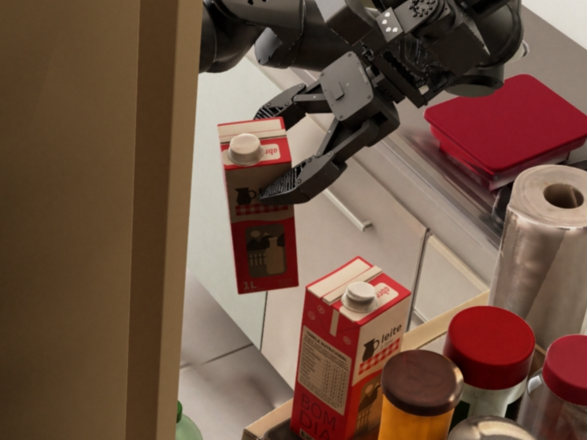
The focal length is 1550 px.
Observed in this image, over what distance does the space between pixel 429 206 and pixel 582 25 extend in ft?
1.709

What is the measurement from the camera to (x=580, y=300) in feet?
5.216

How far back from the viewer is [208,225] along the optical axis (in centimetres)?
303.9

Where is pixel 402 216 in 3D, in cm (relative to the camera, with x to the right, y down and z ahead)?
(17.3, -0.5, 244.1)

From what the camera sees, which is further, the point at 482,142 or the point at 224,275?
the point at 224,275

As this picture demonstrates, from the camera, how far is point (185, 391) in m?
3.112

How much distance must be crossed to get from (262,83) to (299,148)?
137mm

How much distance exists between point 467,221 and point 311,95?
732 millimetres

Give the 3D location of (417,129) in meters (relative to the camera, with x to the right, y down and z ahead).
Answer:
(0.196, -0.144, 2.447)

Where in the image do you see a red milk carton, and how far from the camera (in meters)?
(264,241), 1.644 meters

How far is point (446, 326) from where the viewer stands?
168.5 centimetres

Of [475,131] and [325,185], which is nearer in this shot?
[325,185]

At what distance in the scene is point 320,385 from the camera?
1.455m

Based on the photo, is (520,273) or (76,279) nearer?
(76,279)

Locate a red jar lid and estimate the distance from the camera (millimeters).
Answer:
(488, 333), 1433 millimeters

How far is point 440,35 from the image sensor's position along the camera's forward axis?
4.994ft

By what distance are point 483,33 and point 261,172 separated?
31.2 cm

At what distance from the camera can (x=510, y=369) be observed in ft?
4.612

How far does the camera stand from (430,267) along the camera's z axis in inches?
94.80
